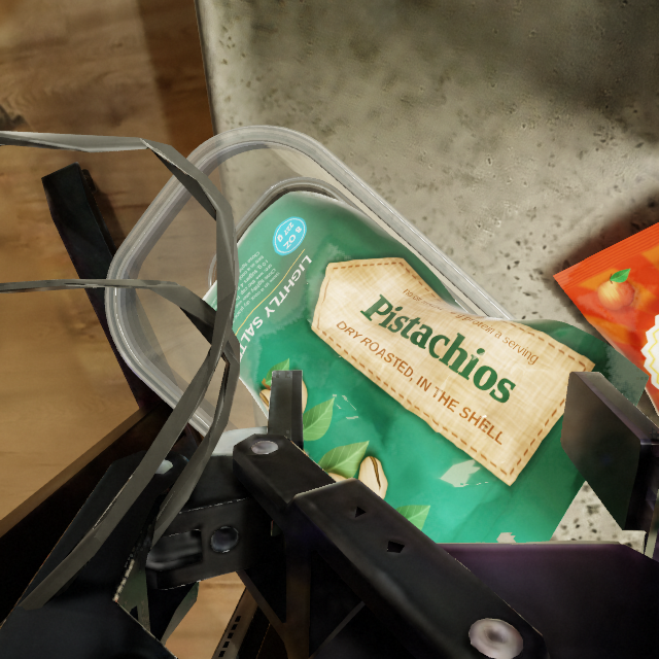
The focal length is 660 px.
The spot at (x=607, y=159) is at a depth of 12 in.
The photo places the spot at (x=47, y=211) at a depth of 51 in.
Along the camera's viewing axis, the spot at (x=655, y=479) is 5 in out.
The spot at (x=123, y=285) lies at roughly 4 in from the camera.
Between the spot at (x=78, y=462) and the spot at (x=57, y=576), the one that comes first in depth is the spot at (x=57, y=576).
